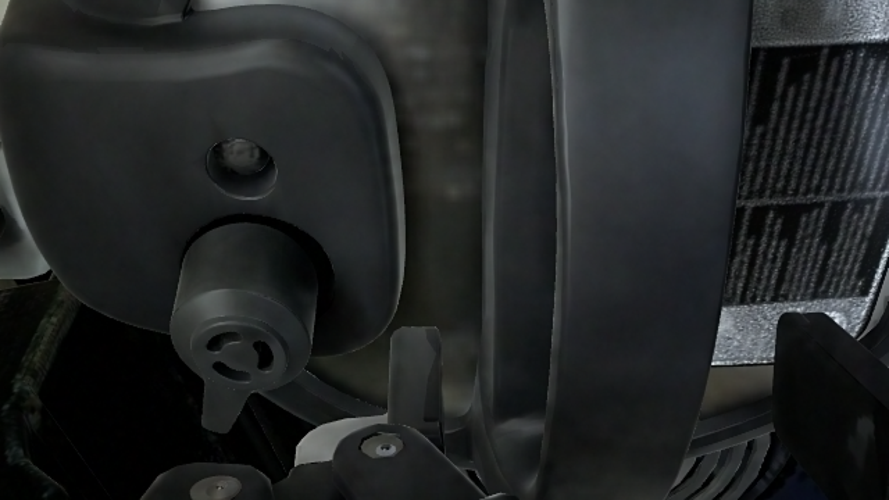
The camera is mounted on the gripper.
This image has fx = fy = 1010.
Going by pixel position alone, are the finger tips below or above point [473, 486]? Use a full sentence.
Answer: The finger tips appear above point [473, 486] in the image.
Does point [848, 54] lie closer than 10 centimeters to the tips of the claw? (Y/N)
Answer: Y
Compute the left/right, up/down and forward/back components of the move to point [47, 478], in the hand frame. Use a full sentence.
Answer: My fingers reach point [47, 478] once I move 16.6 centimeters to the left, 12.8 centimeters down and 17.8 centimeters forward.
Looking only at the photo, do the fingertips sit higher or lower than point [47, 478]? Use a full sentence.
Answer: In the photo, the fingertips appear higher than point [47, 478].
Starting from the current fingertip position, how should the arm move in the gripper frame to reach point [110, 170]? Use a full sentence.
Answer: Using the gripper's own axes, the move from the fingertips to point [110, 170] is 9.1 centimeters to the left, 2.3 centimeters up and 4.1 centimeters forward.
